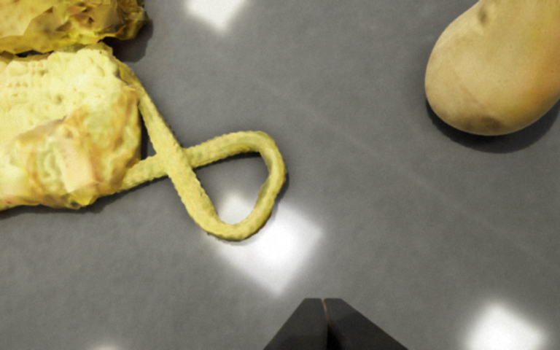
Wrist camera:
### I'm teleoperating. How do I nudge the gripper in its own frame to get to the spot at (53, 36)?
left: 14.2 cm, up: 7.2 cm, forward: 18.6 cm

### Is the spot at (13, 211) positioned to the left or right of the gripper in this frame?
left

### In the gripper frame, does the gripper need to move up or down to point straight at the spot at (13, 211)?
down

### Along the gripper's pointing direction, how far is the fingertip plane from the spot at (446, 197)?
14.9 cm

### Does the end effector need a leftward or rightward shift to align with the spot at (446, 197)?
right

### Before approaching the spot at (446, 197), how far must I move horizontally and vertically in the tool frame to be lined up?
right: 8.0 cm, down: 1.3 cm

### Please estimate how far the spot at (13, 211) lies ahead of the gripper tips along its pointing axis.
16.9 cm

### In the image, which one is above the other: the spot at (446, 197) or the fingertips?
the spot at (446, 197)

